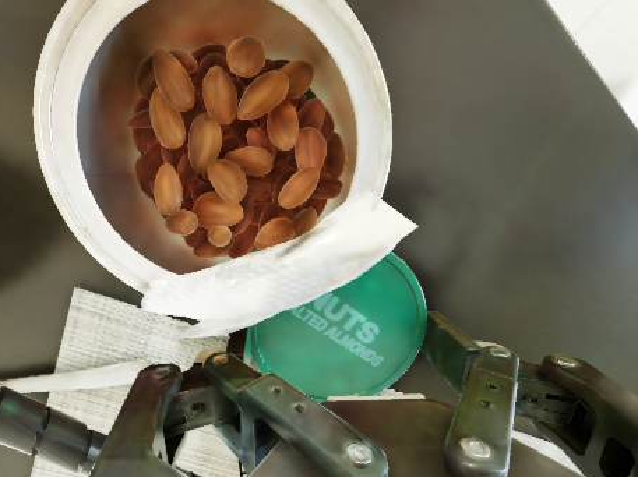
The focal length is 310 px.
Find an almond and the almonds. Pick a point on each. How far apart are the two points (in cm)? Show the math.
Almond: at (198, 152), depth ≈ 10.2 cm
Almonds: at (221, 80), depth ≈ 9.2 cm
Offset in the image plane ≈ 2.0 cm
Depth offset = 10.2 - 9.2 = 1.0 cm
Straight-line distance = √(offset in the image plane² + depth offset²) = √(2.0² + 1.0²) = 2.2 cm
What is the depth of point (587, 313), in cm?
16.2
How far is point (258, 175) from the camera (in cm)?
10.7
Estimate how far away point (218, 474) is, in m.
0.181
